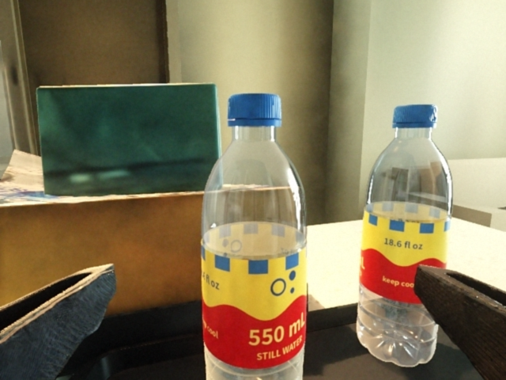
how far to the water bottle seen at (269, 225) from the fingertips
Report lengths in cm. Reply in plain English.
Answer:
About 5.5 cm straight-line.
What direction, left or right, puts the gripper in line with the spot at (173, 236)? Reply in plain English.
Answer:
My answer: left.
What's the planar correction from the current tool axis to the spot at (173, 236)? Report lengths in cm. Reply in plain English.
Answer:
It's 7.4 cm left and 4.2 cm down in the gripper's frame.
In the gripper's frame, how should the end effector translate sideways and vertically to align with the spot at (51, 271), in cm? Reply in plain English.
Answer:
The sideways and vertical offset from the gripper's axis to the spot at (51, 271) is 16.3 cm left and 6.0 cm down.
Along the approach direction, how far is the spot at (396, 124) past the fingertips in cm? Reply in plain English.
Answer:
14.7 cm.
